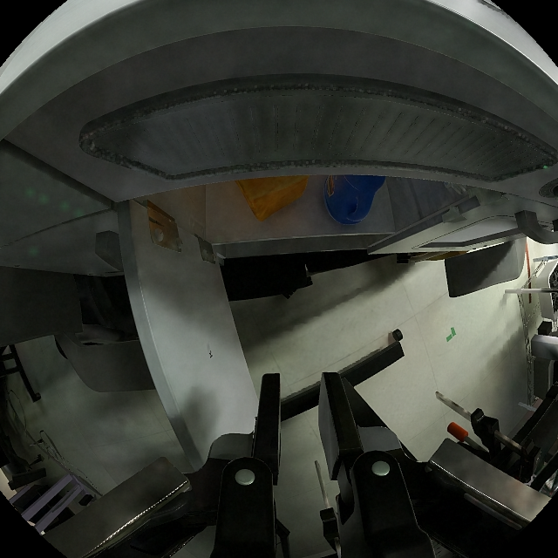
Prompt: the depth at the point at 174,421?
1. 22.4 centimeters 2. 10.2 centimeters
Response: 2

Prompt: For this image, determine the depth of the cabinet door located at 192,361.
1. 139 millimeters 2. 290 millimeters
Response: 1

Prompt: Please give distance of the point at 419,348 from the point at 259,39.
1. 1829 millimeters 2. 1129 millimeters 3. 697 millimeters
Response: 2

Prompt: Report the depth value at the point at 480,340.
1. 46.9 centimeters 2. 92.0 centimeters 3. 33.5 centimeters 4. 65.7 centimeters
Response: 2

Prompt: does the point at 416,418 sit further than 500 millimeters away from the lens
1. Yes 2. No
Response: 1

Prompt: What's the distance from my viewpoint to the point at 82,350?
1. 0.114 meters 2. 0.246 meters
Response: 2

